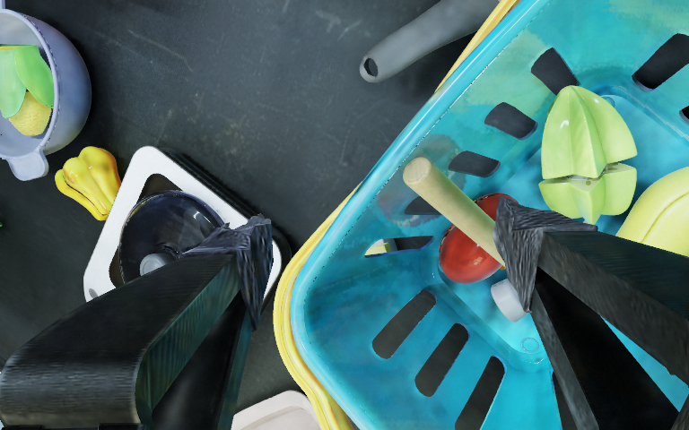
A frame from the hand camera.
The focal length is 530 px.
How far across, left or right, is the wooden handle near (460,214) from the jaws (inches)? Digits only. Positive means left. -1.8
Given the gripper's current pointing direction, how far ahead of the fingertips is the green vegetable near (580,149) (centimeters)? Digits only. 12.7
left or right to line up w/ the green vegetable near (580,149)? right
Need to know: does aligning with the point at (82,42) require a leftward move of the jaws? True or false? true
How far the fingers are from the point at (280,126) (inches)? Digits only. 10.6
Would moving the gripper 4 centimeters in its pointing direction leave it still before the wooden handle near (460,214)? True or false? true
